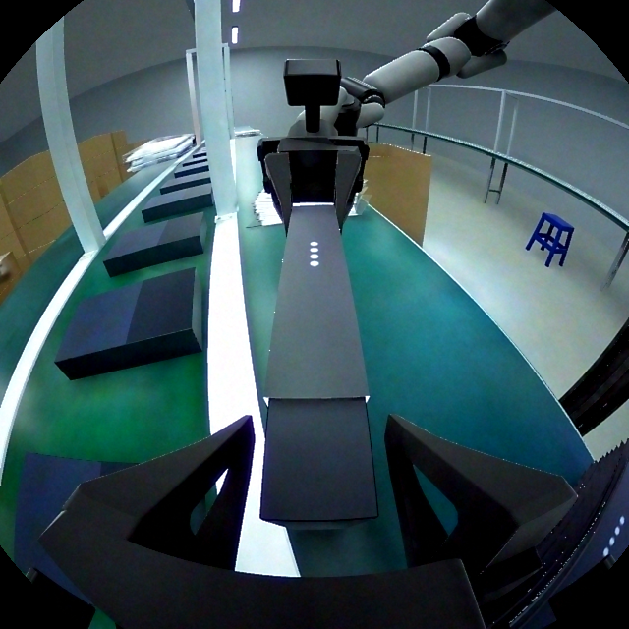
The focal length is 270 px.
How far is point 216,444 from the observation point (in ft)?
0.218

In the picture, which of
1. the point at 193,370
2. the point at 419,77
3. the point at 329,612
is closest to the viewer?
the point at 329,612

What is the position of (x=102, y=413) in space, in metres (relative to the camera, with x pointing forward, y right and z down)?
(0.184, -0.197, 0.092)

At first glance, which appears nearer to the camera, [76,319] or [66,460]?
[66,460]

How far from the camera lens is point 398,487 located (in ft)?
0.265

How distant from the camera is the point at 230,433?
76mm

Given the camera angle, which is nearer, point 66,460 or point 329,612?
point 329,612

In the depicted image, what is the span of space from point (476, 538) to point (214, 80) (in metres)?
0.553

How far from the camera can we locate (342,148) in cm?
20.0

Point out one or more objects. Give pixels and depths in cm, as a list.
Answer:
- dark navy box [121,318]: 23.0 cm
- black box [336,450]: 7.3 cm
- white post [215,150]: 39.3 cm
- dark grey box [295,364]: 9.4 cm

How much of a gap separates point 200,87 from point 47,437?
52.5 cm

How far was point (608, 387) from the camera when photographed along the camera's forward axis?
24.3 centimetres

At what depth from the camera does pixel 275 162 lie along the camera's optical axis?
19.4 centimetres

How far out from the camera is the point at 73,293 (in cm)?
32.5

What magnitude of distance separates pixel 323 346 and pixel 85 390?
0.880ft

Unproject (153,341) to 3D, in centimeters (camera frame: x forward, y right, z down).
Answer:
(21.5, -14.7, 2.5)

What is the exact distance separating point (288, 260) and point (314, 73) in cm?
14.1

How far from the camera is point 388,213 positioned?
88.2 cm
